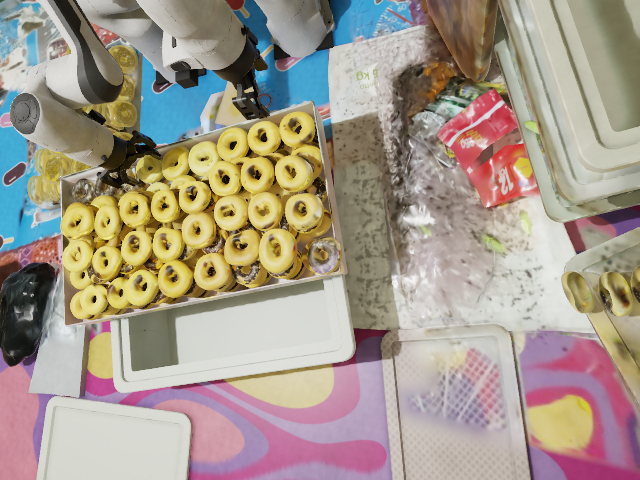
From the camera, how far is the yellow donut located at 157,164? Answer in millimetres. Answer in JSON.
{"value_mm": 1151}
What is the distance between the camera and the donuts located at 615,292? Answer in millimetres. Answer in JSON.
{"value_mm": 783}
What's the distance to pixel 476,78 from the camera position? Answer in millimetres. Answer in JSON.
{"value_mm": 1099}
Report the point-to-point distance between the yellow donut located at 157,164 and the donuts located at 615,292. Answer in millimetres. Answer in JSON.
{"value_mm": 985}
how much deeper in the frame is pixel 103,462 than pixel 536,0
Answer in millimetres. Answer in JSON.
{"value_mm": 637}
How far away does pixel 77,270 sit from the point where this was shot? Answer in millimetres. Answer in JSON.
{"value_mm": 1109}
